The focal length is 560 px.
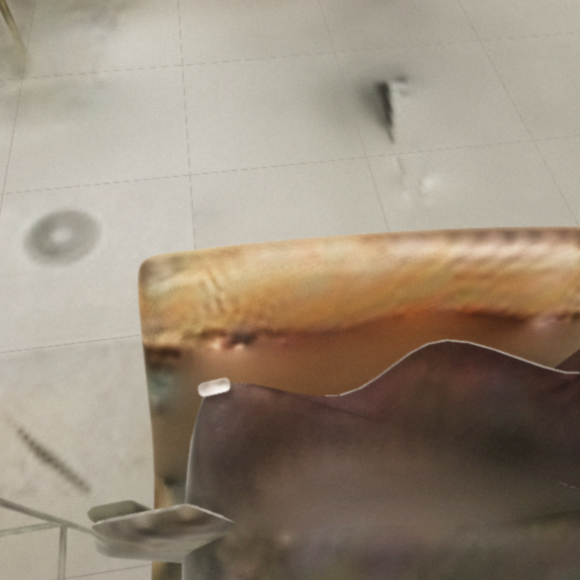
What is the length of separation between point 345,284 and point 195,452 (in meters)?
0.173

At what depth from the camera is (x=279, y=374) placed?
1.645 feet

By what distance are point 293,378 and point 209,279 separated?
0.435 feet

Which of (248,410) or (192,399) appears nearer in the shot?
(248,410)

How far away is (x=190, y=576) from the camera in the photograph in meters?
0.376

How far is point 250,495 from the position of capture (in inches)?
14.49

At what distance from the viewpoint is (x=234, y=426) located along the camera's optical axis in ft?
1.329

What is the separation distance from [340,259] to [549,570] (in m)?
0.259

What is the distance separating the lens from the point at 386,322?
479 millimetres

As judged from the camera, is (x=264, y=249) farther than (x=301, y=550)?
Yes

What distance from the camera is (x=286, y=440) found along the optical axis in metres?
0.403

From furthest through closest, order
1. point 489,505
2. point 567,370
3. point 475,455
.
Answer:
point 567,370
point 475,455
point 489,505

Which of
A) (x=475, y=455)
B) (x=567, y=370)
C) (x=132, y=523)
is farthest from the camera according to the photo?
(x=567, y=370)

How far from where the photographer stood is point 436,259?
44.4 cm

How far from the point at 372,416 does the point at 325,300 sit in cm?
10.1

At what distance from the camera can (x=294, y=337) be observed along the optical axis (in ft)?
1.571

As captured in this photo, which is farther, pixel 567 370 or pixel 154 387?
pixel 154 387

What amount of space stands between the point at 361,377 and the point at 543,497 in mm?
192

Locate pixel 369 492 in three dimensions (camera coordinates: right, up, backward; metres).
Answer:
(0.054, -0.140, -0.377)

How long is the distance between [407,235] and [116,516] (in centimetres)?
29.2

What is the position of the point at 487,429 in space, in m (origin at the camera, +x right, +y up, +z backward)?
(0.147, -0.105, -0.410)

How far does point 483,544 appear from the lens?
1.140ft

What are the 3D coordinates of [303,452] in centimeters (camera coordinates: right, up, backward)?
(1.0, -11.7, -39.9)
